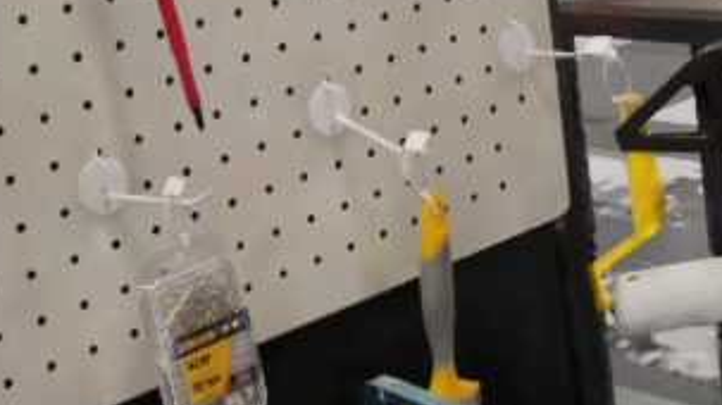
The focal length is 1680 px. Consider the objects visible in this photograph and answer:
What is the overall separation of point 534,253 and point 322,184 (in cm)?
27.2

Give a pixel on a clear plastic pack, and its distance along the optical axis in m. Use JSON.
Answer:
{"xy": [213, 337], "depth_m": 0.982}

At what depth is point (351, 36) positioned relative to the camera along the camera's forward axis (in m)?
1.116

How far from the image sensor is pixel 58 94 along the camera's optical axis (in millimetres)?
985

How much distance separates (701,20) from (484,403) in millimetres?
1089

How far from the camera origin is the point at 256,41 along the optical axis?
3.504ft

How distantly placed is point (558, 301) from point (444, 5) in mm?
302

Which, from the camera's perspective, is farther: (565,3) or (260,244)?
(565,3)

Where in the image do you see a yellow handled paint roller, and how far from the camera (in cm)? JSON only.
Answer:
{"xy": [635, 313], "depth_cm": 110.4}

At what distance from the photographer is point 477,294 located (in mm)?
1301

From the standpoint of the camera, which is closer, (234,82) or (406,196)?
(234,82)

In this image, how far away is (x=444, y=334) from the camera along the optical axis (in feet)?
3.533

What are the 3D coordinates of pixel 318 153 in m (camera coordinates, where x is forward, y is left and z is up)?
(1.111, 0.028, 0.032)

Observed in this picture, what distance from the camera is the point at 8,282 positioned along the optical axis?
3.216 feet

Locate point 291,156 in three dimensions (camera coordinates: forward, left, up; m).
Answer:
(1.098, 0.045, 0.030)

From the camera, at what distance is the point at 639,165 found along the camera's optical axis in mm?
1101

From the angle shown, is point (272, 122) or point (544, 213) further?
point (544, 213)

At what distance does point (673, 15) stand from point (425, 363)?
3.772ft

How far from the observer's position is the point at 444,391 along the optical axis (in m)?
1.084
